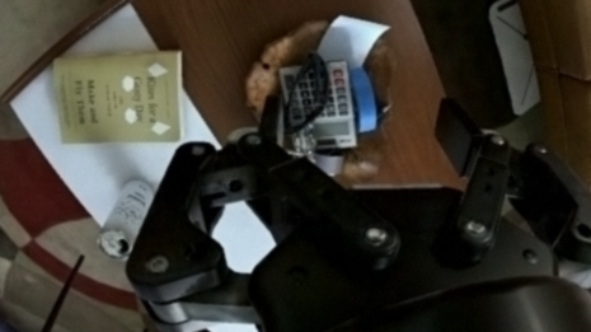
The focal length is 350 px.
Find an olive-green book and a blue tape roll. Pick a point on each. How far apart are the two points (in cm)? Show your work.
Olive-green book: at (84, 110), depth ≈ 46.4 cm
Blue tape roll: at (356, 75), depth ≈ 48.2 cm
Difference in the image plane ≈ 41.7 cm
Depth difference = 48.2 − 46.4 = 1.8 cm
Distance = √(difference in the image plane² + depth difference²) = √(41.7² + 1.8²) = 41.7 cm
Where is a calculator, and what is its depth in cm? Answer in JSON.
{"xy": [337, 132], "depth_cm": 54.1}
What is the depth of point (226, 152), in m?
0.120
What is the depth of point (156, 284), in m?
0.067
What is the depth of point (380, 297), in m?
0.067
